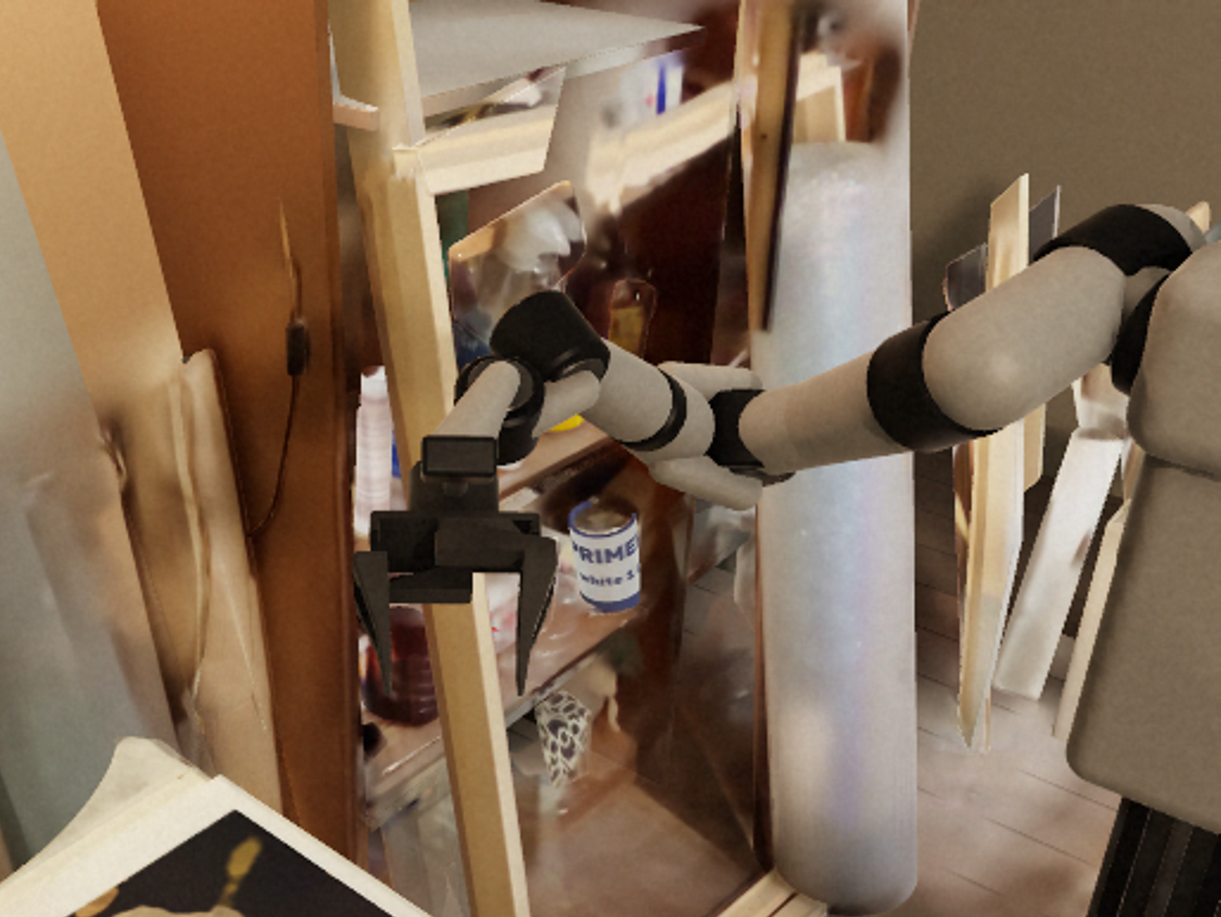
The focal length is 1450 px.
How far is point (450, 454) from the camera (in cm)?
79.3
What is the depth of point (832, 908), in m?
1.89
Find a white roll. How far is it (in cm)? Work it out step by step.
Position in the image: (861, 540)
Endpoints: (765, 685), (914, 683)
Span in the image = √((914 − 765)² + (685 − 683)²) = 149 px
True span ≈ 18.4 cm
Distance = focal length × true span / span in the image = 1450 × 18.4 / 149 = 179.1 cm
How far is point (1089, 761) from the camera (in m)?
1.08
